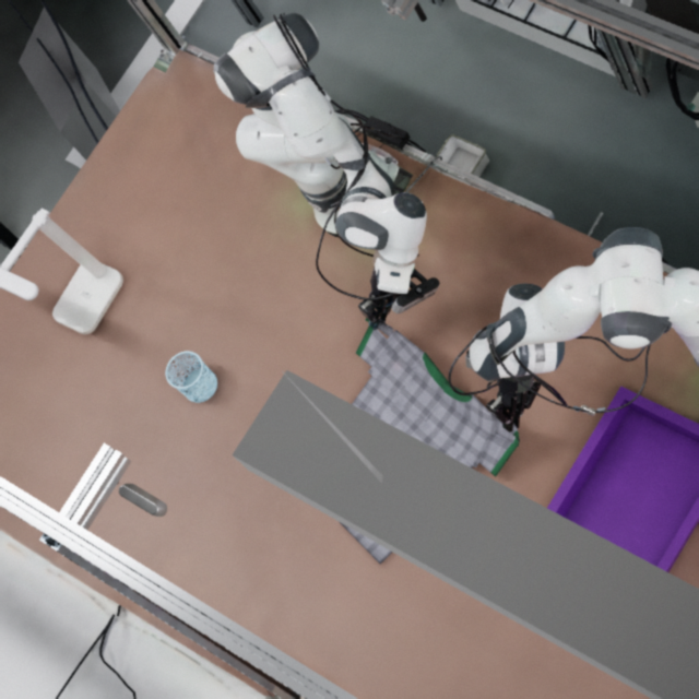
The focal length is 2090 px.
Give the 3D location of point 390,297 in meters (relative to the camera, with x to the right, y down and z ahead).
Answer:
(0.087, -0.110, 4.434)

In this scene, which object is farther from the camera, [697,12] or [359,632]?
[697,12]

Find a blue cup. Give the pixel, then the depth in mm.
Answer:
(198,391), 4690 mm

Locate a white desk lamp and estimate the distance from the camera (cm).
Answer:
(76, 309), 486.2 cm

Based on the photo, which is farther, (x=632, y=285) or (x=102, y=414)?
(x=102, y=414)

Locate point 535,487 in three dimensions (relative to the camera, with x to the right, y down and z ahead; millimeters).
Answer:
(386, 287, 4342)

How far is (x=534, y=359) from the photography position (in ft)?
13.15

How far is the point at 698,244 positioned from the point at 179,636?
171.4 cm

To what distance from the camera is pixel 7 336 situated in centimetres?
492.0

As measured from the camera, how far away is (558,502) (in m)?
4.25

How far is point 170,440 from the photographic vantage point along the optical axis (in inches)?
183.76

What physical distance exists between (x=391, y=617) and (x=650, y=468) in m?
0.62

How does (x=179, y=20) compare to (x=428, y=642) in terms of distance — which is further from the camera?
(x=179, y=20)

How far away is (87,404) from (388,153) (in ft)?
2.92

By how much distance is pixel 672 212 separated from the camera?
5.32 m

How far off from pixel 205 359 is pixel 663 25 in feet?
5.63

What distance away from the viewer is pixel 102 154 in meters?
5.04

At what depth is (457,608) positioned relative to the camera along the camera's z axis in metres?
4.29

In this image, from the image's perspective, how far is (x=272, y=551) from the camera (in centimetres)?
448.1
